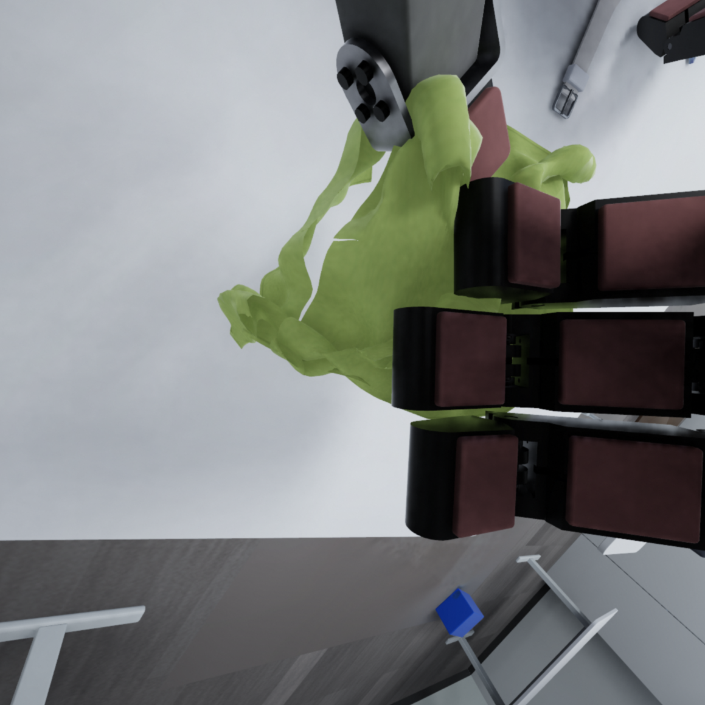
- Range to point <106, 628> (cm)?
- I'd estimate 130.5 cm.
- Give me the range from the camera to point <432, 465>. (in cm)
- Estimated at 7.3 cm.
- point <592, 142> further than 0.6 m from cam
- no
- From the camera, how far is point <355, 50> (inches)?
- Depth: 2.7 in.
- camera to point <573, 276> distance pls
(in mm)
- Its depth is about 91 mm.
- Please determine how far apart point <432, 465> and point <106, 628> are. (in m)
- Around 1.966 m, point to point.
